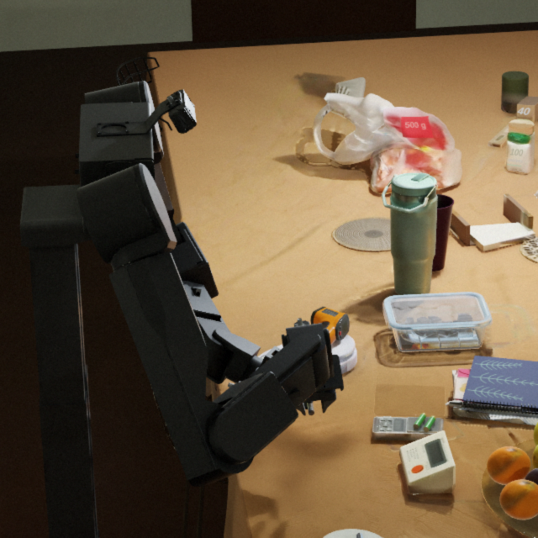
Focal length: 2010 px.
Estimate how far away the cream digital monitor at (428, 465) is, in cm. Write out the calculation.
Physical size ≈ 8.8 cm
Edges: (403, 472), (453, 460)
Size in pixels = sqrt((453 - 403)^2 + (472 - 460)^2) = 51 px
Depth = focal length * physical size / size in pixels = 2010 * 8.8 / 51 = 346.8 cm
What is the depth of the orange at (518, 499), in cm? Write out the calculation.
Physical size ≈ 6.2 cm
Edges: (518, 480), (518, 519)
Size in pixels = 519 - 480 = 39 px
Depth = focal length * physical size / size in pixels = 2010 * 6.2 / 39 = 319.5 cm
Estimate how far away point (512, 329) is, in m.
3.84
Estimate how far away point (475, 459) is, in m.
3.39
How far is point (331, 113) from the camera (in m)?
4.98
